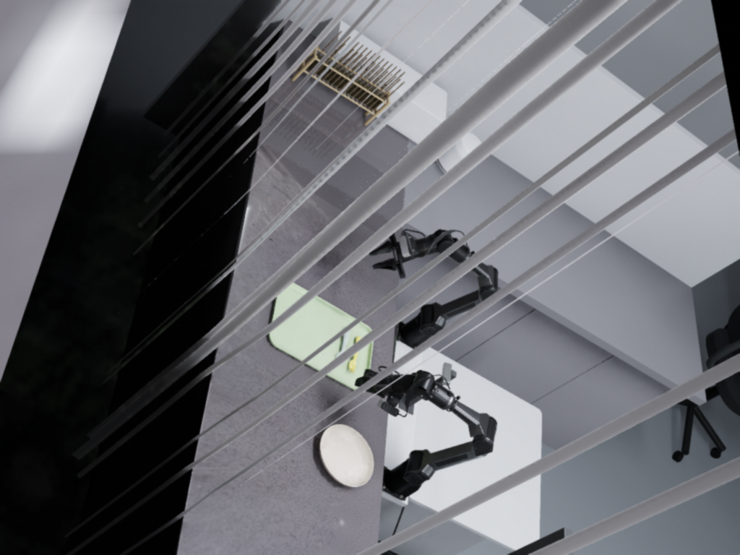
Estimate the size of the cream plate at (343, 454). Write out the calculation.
Actual size ≈ 19.1 cm
Edge pixels: (323, 433), (369, 479)
Size in pixels = √((369 − 323)² + (479 − 433)²) = 65 px
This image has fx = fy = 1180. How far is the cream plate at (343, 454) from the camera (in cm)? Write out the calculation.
Depth = focal length × actual size / size in pixels = 1180 × 19.1 / 65 = 346.7 cm
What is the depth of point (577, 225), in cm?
500.3
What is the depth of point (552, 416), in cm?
529.3
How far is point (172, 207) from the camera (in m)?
4.506
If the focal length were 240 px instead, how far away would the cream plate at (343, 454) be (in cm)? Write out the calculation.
Depth = focal length × actual size / size in pixels = 240 × 19.1 / 65 = 70.5 cm
